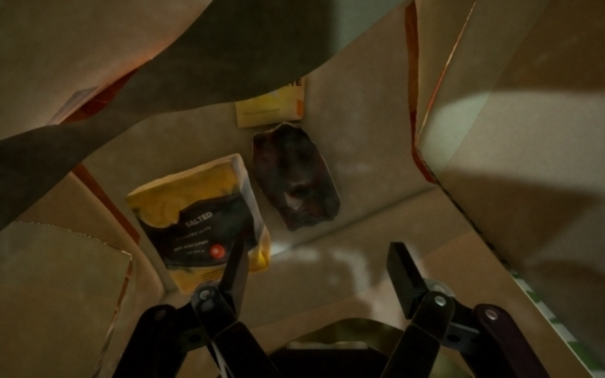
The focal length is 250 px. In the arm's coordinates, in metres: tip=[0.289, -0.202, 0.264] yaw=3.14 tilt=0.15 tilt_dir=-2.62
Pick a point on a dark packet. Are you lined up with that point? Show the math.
Dark packet: pixel (301, 191)
Going straight down, the gripper lands at: (291, 156)
Gap right in the image ≈ 0.013 m
Gap up in the image ≈ -0.057 m
Image right, in the arm's axes = (cos(yaw), sin(yaw)) = (cos(3.14), sin(3.14)) = (-1.000, 0.002)
Image up, in the arm's axes = (-sin(yaw), cos(yaw)) = (-0.002, -1.000)
Move = gap right × image right + gap up × image up = 0.013 × (-1.000, 0.002) + (-0.057) × (-0.002, -1.000) = (-0.013, 0.057) m
Target = tip + move = (0.289, -0.202) + (-0.013, 0.057) = (0.276, -0.145) m
Distance to move = √((-0.013)² + 0.057²) = 0.058 m
Lined up (within 0.02 m)? 0.058 ≥ 0.02, so no
